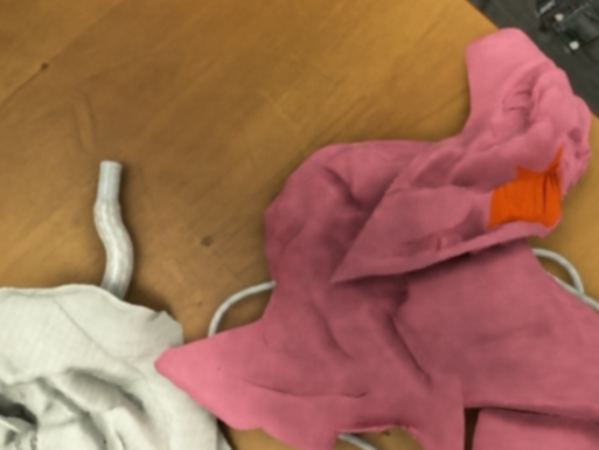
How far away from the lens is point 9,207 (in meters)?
0.290

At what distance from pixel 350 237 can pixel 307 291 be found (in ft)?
0.124

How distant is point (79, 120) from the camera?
0.294 m

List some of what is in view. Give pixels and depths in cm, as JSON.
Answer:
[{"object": "pink shirt", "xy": [402, 296], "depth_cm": 23.7}, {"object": "thick white rope", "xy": [108, 201], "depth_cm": 27.2}]

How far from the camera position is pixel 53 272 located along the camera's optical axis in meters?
0.283

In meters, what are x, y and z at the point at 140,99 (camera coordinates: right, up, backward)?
(-0.099, 0.078, -0.294)

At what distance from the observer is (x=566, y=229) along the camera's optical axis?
0.267 meters

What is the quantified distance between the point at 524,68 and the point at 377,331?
6.72 inches

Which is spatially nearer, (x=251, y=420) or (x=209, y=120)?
(x=251, y=420)

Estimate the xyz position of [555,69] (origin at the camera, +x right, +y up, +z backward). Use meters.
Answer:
(0.147, 0.088, -0.256)

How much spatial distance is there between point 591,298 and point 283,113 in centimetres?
20.9

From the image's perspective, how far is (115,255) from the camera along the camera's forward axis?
26.7 cm

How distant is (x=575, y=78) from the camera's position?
1164 mm

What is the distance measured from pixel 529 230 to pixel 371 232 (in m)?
0.077

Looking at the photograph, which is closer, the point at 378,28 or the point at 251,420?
the point at 251,420

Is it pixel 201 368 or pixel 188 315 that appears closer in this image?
pixel 201 368

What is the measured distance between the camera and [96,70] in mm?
298

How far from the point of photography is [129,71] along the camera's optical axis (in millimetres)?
297
